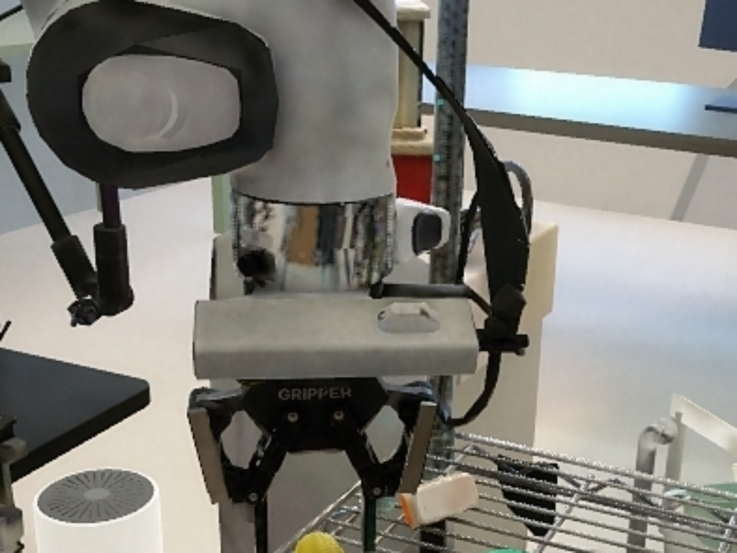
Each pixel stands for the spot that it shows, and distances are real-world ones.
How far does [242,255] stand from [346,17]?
0.437 feet

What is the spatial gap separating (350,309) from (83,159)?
5.53 inches

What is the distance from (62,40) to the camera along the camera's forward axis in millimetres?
510

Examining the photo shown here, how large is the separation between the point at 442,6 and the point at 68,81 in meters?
0.349

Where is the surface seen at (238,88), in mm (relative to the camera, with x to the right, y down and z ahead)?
(-59, -86, 519)

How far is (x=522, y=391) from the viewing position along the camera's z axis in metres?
1.121

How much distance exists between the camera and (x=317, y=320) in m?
0.530

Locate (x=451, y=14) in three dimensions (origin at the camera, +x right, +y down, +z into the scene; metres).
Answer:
(0.059, -0.184, 0.783)

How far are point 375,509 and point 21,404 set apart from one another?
346mm

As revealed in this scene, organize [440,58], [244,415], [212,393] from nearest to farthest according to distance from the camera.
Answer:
[212,393]
[440,58]
[244,415]

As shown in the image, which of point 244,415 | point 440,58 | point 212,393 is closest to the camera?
point 212,393

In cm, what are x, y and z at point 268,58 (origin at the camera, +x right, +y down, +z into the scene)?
(-4.6, -10.1, 52.8)

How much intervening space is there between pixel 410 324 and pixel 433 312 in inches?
0.55

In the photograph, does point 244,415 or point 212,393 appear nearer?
point 212,393

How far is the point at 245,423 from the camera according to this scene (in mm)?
1052

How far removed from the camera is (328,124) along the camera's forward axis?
0.543 m

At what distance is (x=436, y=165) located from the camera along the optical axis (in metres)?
0.819

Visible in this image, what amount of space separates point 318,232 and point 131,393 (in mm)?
384

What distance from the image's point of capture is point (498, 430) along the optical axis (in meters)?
1.076

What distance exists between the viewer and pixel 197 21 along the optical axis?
51.8 centimetres

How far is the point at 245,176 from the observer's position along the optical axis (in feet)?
1.839

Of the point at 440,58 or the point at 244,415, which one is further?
the point at 244,415
